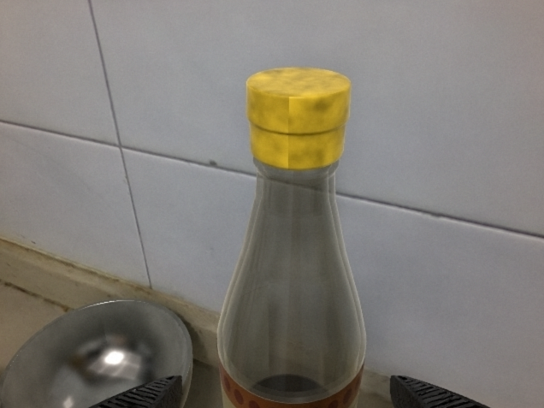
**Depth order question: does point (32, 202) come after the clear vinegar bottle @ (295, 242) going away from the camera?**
yes

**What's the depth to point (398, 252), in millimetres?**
Estimated at 215 mm.

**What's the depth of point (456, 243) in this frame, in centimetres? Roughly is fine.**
I'd say 20 cm.

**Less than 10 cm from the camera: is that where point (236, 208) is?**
no

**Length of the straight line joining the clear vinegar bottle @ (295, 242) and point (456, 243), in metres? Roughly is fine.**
Around 0.10 m, point to point.

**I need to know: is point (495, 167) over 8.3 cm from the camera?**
yes

